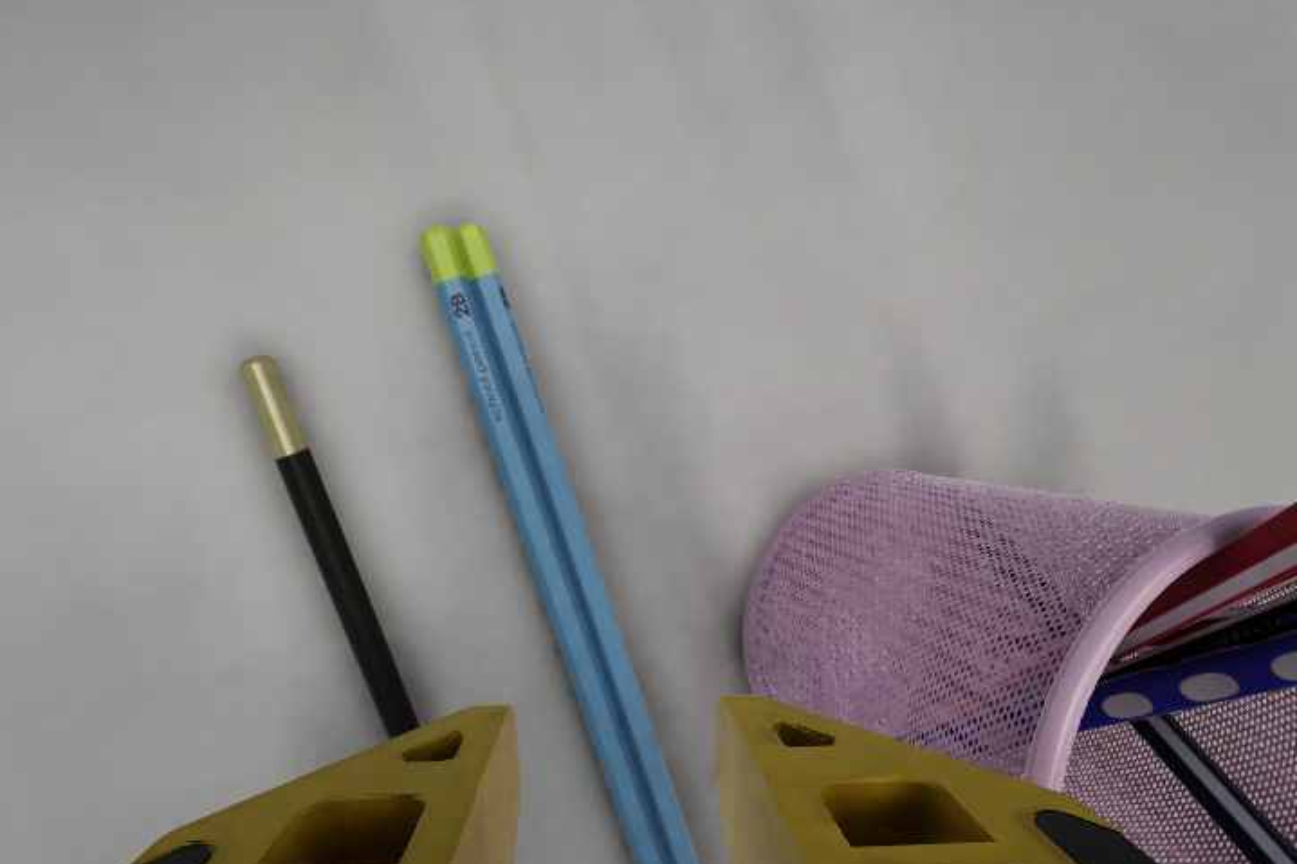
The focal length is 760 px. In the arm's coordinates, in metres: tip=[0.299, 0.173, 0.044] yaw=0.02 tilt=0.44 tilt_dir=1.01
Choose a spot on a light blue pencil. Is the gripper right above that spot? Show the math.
Light blue pencil: at (616, 655)
Spot straight below the gripper: (511, 569)
Offset right in the picture ≈ 0.023 m
Offset up in the picture ≈ -0.019 m
Picture right, in the arm's axes = (cos(yaw), sin(yaw)) = (cos(0.02), sin(0.02)) = (1.000, 0.020)
Picture up, in the arm's axes = (-sin(yaw), cos(yaw)) = (-0.020, 1.000)
Move = offset right · picture right + offset up · picture up = 0.023 · (1.000, 0.020) + (-0.019) · (-0.020, 1.000) = (0.023, -0.019) m
Goal = tip + move = (0.299, 0.173) + (0.023, -0.019) = (0.322, 0.154) m
Length of the move = √(0.023² + (-0.019)²) = 0.030 m
Lined up (within 0.02 m)? 0.030 ≥ 0.02, so no
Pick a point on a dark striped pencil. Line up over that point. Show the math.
Dark striped pencil: at (1218, 798)
Spot straight below the gripper: (511, 569)
Offset right in the picture ≈ 0.116 m
Offset up in the picture ≈ -0.036 m
Picture right, in the arm's axes = (cos(yaw), sin(yaw)) = (cos(0.02), sin(0.02)) = (1.000, 0.020)
Picture up, in the arm's axes = (-sin(yaw), cos(yaw)) = (-0.020, 1.000)
Move = offset right · picture right + offset up · picture up = 0.116 · (1.000, 0.020) + (-0.036) · (-0.020, 1.000) = (0.117, -0.034) m
Goal = tip + move = (0.299, 0.173) + (0.117, -0.034) = (0.416, 0.139) m
Length of the move = √(0.117² + (-0.034)²) = 0.122 m
Lined up to begin with (within 0.02 m)? 0.122 ≥ 0.02, so no
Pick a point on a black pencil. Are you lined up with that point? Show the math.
Black pencil: at (365, 628)
Spot straight below the gripper: (511, 569)
Offset right in the picture ≈ -0.032 m
Offset up in the picture ≈ -0.007 m
Picture right, in the arm's axes = (cos(yaw), sin(yaw)) = (cos(0.02), sin(0.02)) = (1.000, 0.020)
Picture up, in the arm's axes = (-sin(yaw), cos(yaw)) = (-0.020, 1.000)
Move = offset right · picture right + offset up · picture up = -0.032 · (1.000, 0.020) + (-0.007) · (-0.020, 1.000) = (-0.032, -0.008) m
Goal = tip + move = (0.299, 0.173) + (-0.032, -0.008) = (0.267, 0.165) m
Length of the move = √((-0.032)² + (-0.008)²) = 0.033 m
Lined up (within 0.02 m)? 0.033 ≥ 0.02, so no
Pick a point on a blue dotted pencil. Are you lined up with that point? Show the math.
Blue dotted pencil: at (1213, 668)
Spot straight below the gripper: (511, 569)
Offset right in the picture ≈ 0.098 m
Offset up in the picture ≈ -0.005 m
Picture right, in the arm's axes = (cos(yaw), sin(yaw)) = (cos(0.02), sin(0.02)) = (1.000, 0.020)
Picture up, in the arm's axes = (-sin(yaw), cos(yaw)) = (-0.020, 1.000)
Move = offset right · picture right + offset up · picture up = 0.098 · (1.000, 0.020) + (-0.005) · (-0.020, 1.000) = (0.098, -0.003) m
Goal = tip + move = (0.299, 0.173) + (0.098, -0.003) = (0.397, 0.170) m
Length of the move = √(0.098² + (-0.003)²) = 0.098 m
Lined up (within 0.02 m)? 0.098 ≥ 0.02, so no
